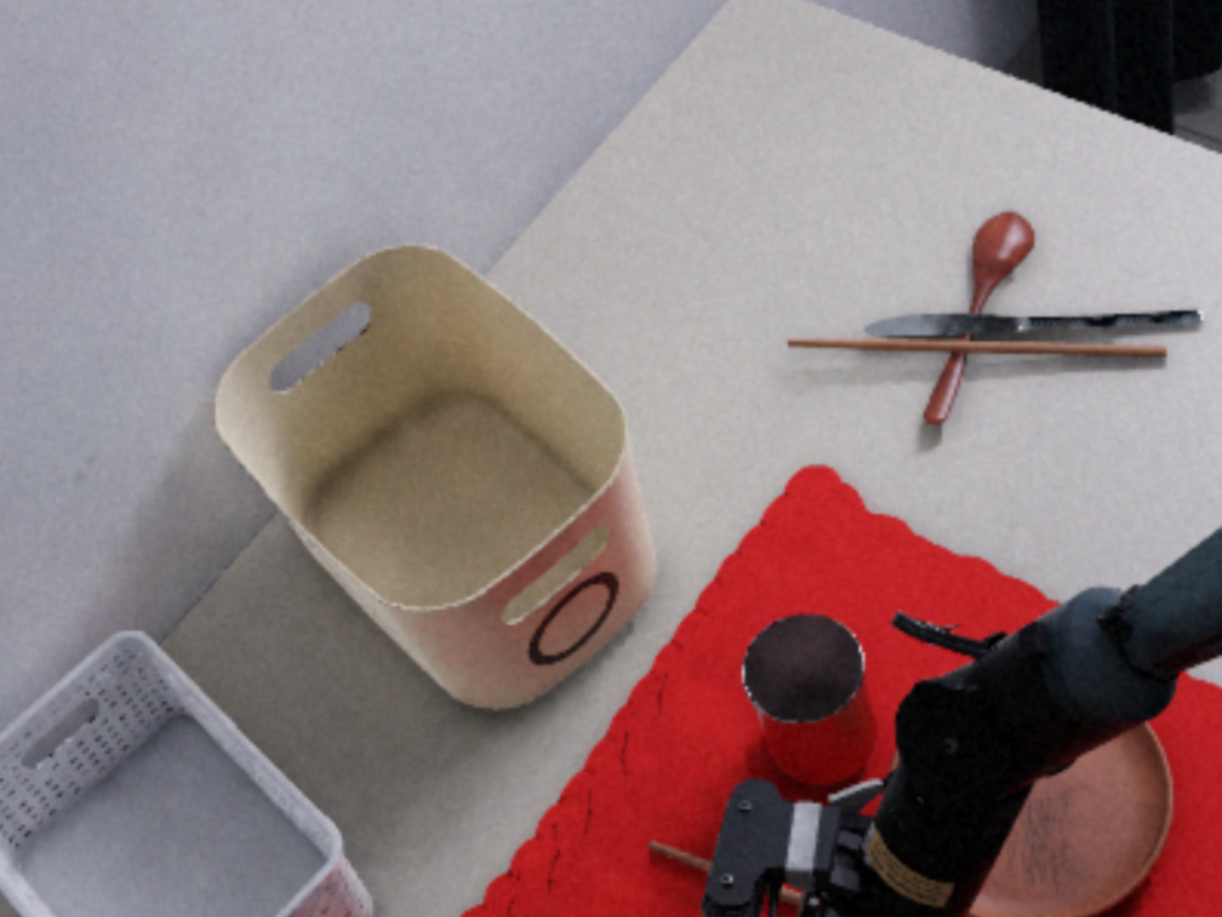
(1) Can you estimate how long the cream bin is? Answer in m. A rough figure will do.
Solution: about 0.3m
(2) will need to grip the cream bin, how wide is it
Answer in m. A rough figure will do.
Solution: about 0.2m
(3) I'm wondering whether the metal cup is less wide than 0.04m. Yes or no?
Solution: no
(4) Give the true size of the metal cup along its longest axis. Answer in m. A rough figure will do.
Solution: about 0.1m
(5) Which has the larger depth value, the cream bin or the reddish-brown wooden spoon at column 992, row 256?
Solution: the reddish-brown wooden spoon
